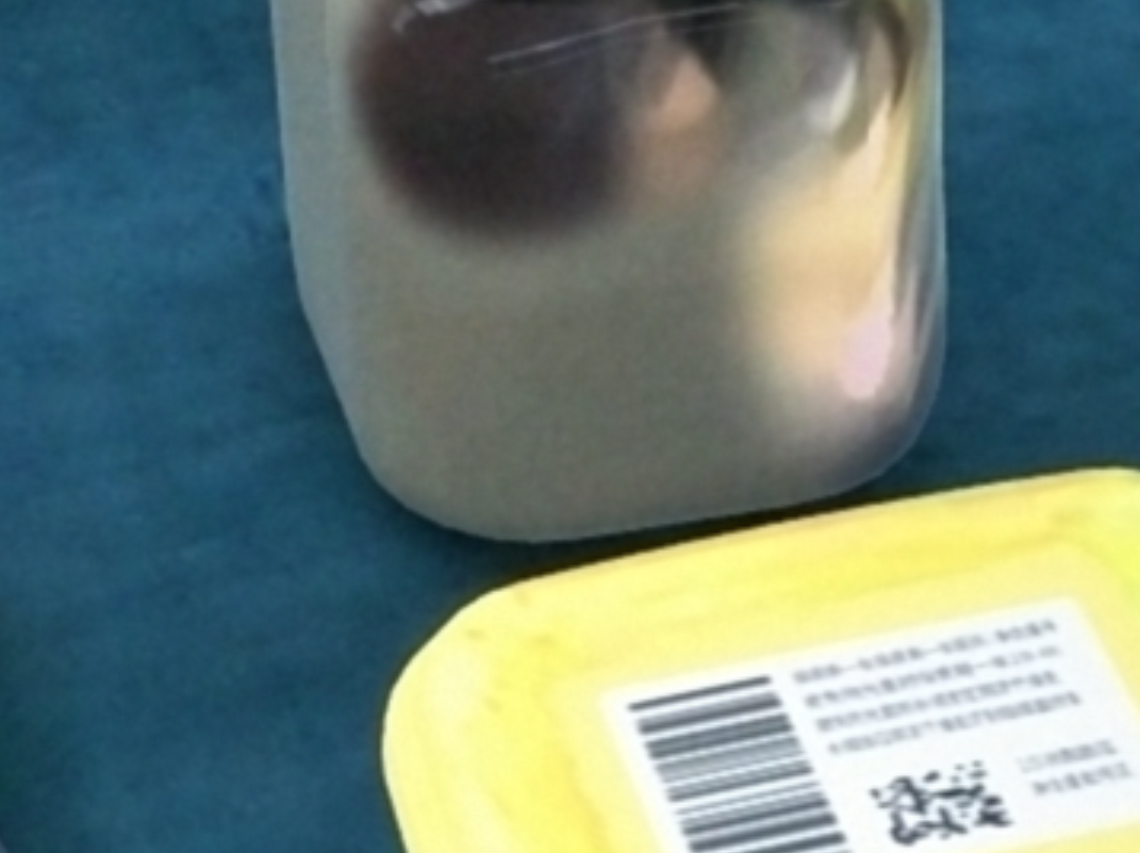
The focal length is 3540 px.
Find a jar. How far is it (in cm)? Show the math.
Pixel: (499, 199)
Edges: (284, 174), (941, 164)
Span in the image = sqrt((941 - 284)^2 + (174 - 164)^2) = 657 px
Physical span: about 8.1 cm
Distance = focal length * physical span / span in the image = 3540 * 8.1 / 657 = 43.6 cm
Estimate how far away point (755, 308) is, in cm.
41.5
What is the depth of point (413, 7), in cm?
39.3
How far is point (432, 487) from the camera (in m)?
0.43
